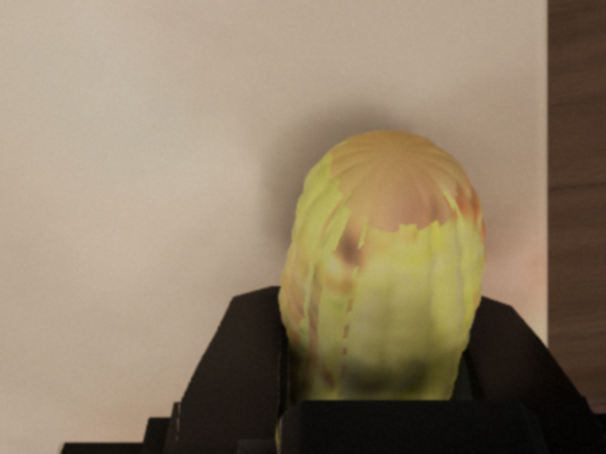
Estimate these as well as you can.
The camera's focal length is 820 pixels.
Distance from camera: which is greater, pixel <58, 93> or pixel <10, 317>?
pixel <10, 317>
Which of pixel <559, 335> and pixel <589, 417> is the camera farther from?
pixel <559, 335>
Depth ordering question: pixel <241, 16> in front of pixel <262, 282> relative to the camera?
yes
I'd like the distance from the camera to pixel <53, 125>. Report lengths in centimetres. No need to be exact.
15 centimeters
